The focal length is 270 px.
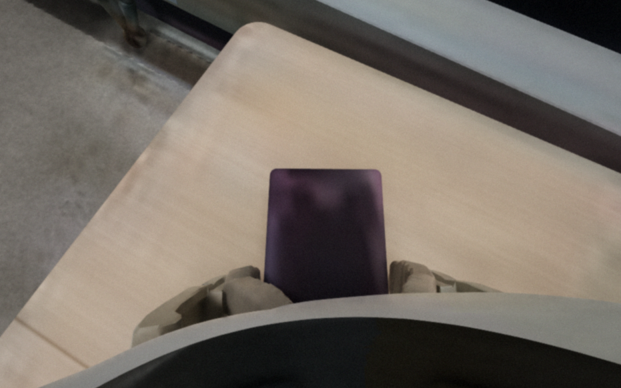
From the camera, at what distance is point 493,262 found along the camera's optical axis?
188 mm

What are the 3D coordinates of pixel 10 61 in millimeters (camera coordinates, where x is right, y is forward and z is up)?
(-879, 802, 389)

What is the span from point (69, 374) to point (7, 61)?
109.1 cm

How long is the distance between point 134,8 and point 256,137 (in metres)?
0.771

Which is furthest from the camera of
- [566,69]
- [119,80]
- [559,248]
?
[119,80]

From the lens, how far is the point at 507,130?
0.218 m

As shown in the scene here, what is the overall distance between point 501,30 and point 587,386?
34.9 cm

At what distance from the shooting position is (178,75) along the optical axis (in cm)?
78.3

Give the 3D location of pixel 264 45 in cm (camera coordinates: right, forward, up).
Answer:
(-4.2, 24.5, 13.4)

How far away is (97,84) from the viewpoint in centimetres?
77.5

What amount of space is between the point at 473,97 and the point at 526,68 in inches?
1.89

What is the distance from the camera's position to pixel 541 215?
197 millimetres

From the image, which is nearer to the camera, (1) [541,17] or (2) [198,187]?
(2) [198,187]

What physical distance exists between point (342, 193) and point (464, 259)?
112 mm

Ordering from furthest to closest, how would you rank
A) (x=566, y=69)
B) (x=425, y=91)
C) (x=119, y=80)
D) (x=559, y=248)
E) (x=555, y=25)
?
1. (x=119, y=80)
2. (x=555, y=25)
3. (x=566, y=69)
4. (x=425, y=91)
5. (x=559, y=248)

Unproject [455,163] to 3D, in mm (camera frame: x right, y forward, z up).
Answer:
(114, 210, 24)

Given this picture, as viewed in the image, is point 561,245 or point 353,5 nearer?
point 561,245

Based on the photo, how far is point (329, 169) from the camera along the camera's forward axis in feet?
0.490

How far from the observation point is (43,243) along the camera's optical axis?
2.112ft

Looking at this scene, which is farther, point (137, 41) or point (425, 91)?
point (137, 41)

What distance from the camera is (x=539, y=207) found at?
7.83 inches

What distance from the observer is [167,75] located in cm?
78.2

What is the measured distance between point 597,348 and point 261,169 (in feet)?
0.677
